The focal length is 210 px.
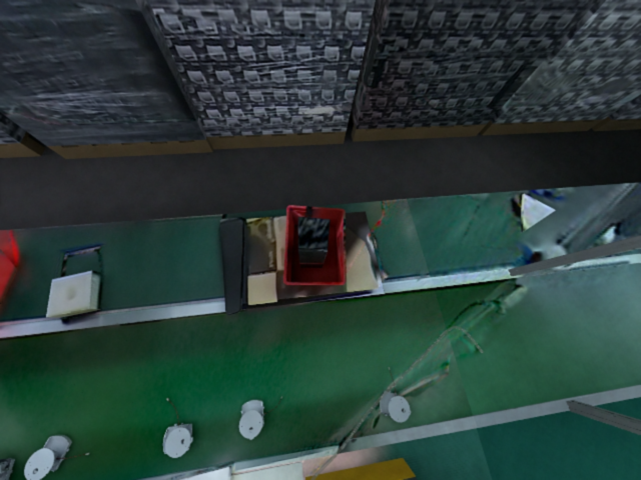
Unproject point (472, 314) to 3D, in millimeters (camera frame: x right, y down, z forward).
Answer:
(559, 275, 779)

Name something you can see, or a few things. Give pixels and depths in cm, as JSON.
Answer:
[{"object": "black block", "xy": [310, 240], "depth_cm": 59.7}, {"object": "cream rectangular block", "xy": [63, 303], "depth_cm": 67.4}, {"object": "white plastic housing", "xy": [63, 442], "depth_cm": 58.4}]

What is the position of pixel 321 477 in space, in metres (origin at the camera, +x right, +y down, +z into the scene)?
(0.001, 0.655, 0.582)

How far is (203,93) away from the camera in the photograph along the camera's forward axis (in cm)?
145.9

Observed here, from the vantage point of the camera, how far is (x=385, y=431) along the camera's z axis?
2.094 ft

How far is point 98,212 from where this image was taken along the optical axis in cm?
163.2

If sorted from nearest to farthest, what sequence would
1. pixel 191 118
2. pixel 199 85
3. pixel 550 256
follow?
pixel 550 256
pixel 199 85
pixel 191 118

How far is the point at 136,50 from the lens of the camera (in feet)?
3.86

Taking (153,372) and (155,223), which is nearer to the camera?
(153,372)

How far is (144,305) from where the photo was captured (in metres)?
0.72

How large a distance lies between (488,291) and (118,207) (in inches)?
95.44

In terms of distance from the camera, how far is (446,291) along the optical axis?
2.640ft

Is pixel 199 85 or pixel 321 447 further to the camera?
pixel 199 85

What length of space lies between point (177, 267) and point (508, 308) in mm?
1242

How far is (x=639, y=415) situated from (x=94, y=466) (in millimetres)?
1665

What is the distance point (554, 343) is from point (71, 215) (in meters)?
2.92

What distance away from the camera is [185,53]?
4.072 ft

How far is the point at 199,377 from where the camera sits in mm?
659
